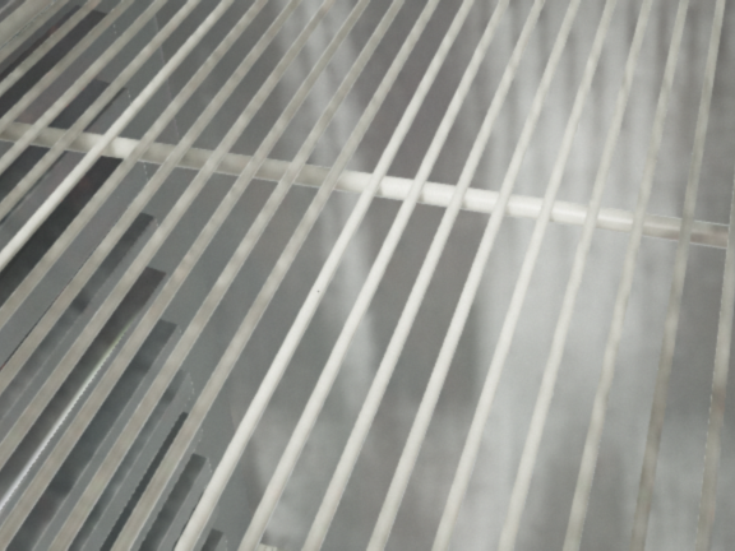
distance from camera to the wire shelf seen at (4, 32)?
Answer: roughly 320 mm
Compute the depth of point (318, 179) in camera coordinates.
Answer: roughly 261 mm
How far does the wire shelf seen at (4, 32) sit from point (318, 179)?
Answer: roughly 120 mm
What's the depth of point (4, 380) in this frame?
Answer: roughly 209 mm
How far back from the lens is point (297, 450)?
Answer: roughly 192 mm
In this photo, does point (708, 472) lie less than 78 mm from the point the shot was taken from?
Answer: no
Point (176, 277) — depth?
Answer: roughly 230 mm
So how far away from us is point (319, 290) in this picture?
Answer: roughly 225 mm
